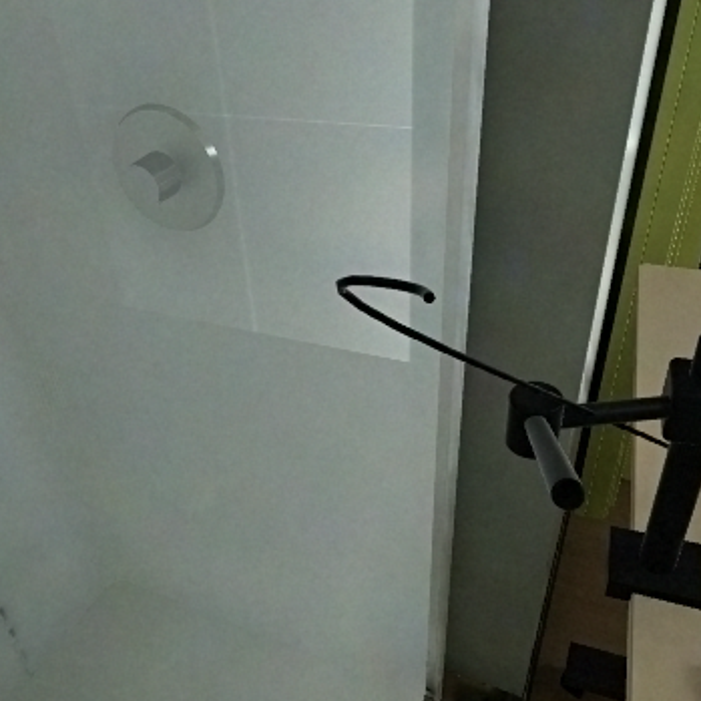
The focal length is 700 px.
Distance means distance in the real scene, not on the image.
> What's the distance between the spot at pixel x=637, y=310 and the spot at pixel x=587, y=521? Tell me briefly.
approx 0.810 m
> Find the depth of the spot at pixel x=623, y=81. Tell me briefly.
Depth: 0.671 m.
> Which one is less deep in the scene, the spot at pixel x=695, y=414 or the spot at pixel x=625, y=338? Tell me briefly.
Looks like the spot at pixel x=695, y=414.
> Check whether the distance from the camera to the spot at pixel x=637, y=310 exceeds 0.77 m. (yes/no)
yes
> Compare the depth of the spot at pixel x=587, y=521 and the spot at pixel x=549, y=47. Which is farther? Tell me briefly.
The spot at pixel x=587, y=521, by depth.
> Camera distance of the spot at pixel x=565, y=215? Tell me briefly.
Looks like 0.761 m.
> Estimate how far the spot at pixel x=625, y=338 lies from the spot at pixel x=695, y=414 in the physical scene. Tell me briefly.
Around 0.932 m, point to point.
